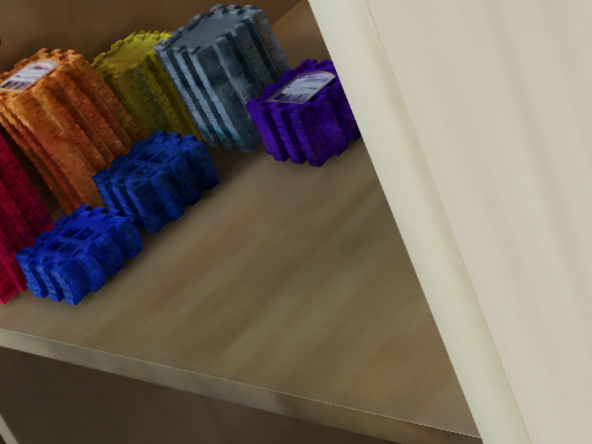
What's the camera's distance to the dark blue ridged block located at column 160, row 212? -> 72.3cm
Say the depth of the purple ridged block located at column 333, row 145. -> 71.2cm
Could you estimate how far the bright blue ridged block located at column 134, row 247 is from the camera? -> 70.6cm
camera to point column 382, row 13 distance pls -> 24.6cm
